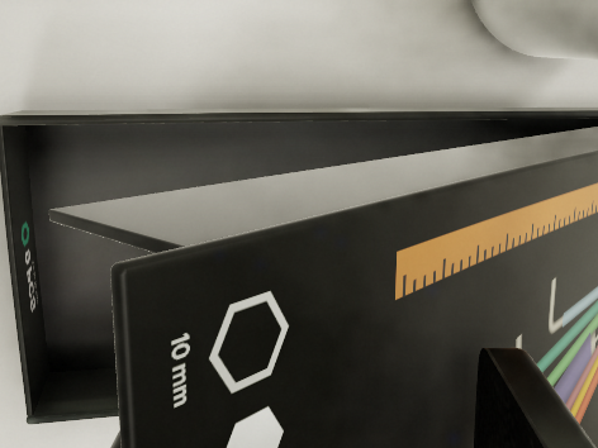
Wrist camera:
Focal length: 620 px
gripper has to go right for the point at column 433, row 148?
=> Yes.
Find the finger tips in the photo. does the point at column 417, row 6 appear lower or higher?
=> Higher.
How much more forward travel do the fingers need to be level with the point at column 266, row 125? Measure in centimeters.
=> Around 13.4 cm.
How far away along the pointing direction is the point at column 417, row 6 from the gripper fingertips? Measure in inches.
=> Around 5.8 in.
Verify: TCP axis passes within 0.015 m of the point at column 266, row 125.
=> No.
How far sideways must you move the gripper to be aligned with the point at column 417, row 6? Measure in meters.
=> Right by 0.032 m.
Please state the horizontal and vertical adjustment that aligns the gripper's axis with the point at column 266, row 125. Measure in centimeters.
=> Left by 2.2 cm; up by 3.1 cm.
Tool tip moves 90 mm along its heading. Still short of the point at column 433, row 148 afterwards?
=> Yes.
